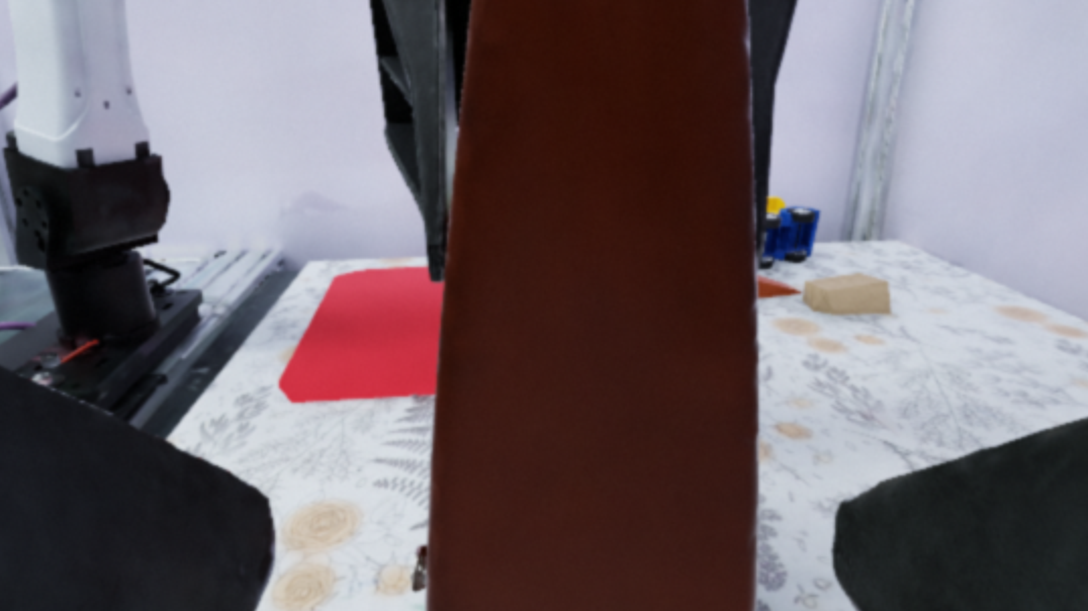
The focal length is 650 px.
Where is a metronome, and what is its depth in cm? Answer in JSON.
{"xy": [625, 494], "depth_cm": 13.0}
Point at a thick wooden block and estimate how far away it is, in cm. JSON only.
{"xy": [866, 288], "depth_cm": 56.4}
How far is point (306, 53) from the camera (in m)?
0.73
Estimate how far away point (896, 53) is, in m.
0.75
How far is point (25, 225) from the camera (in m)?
0.43
